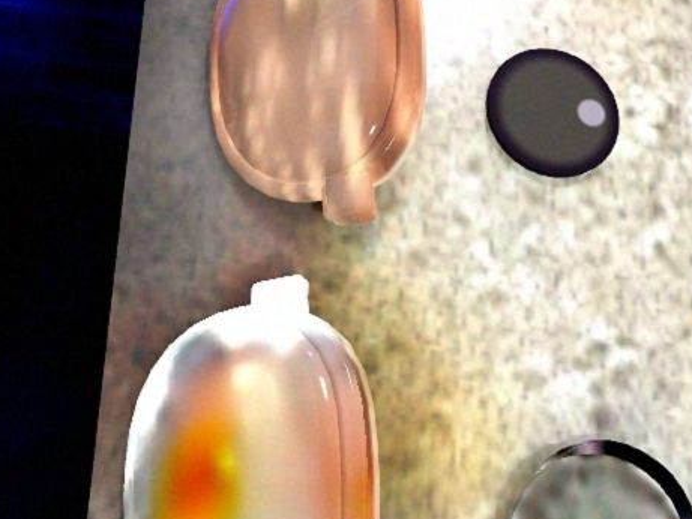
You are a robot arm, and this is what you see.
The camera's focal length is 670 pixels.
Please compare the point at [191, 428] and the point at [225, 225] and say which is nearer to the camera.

The point at [191, 428].

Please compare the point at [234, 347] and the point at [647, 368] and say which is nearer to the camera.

The point at [234, 347].

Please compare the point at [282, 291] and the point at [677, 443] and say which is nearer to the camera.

The point at [282, 291].

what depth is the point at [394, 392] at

Approximately 5.6 inches.

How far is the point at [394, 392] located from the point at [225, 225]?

Approximately 2.0 inches.

